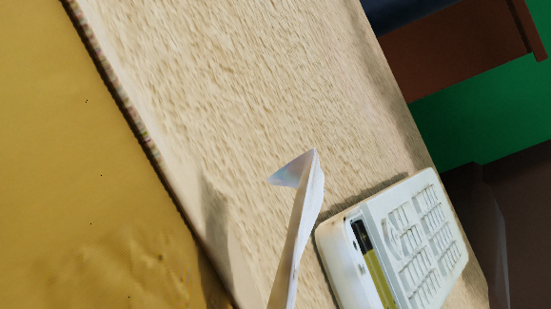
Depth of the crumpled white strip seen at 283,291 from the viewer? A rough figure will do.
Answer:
8 inches
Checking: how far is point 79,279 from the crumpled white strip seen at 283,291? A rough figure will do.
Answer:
2 inches
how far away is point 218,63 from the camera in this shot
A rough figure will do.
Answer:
11 inches
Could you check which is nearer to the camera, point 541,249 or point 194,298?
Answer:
Point 194,298
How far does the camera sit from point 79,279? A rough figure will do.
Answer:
7 inches
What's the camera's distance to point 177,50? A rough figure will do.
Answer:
10 inches
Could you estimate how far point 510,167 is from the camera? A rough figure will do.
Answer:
89 inches
